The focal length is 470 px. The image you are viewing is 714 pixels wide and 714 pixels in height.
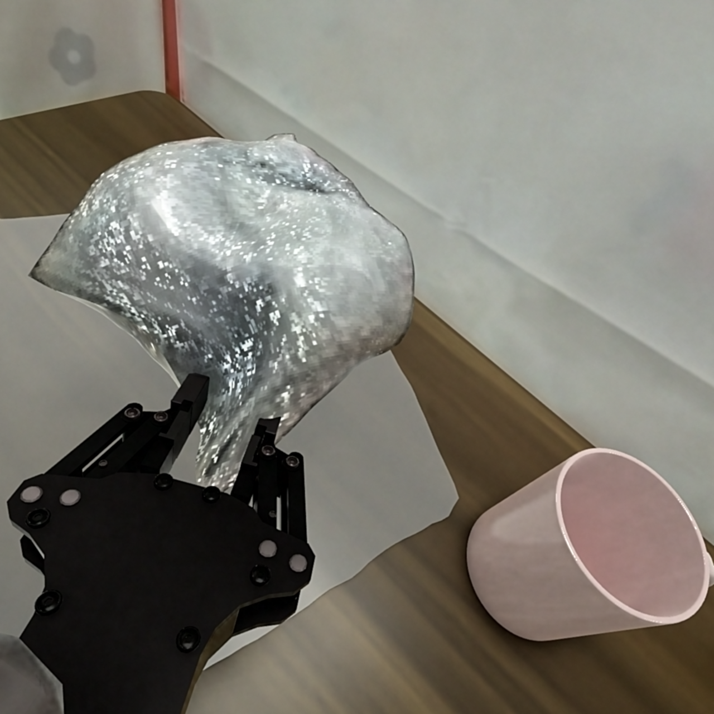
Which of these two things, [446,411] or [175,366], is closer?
[175,366]

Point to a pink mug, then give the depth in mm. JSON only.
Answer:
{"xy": [606, 505], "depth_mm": 278}

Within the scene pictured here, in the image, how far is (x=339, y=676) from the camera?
9.52 inches

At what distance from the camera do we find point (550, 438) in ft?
1.201

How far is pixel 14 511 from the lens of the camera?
0.437 feet

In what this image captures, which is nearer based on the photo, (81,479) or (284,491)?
(81,479)

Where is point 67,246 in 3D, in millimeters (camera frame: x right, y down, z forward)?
(-122, -47, 199)

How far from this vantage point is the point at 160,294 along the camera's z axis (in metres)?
0.198

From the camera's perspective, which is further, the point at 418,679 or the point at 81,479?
the point at 418,679

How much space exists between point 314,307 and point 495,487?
221 mm

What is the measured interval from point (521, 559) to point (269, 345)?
16.8cm

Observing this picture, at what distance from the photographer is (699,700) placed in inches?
11.17

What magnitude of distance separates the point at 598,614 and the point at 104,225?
10.62 inches

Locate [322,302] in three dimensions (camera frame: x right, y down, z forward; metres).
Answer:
(-0.013, -0.020, 0.173)

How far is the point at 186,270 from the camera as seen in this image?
181 millimetres

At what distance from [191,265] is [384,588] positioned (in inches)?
8.15

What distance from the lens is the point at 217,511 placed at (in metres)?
0.150

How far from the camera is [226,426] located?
0.658 ft
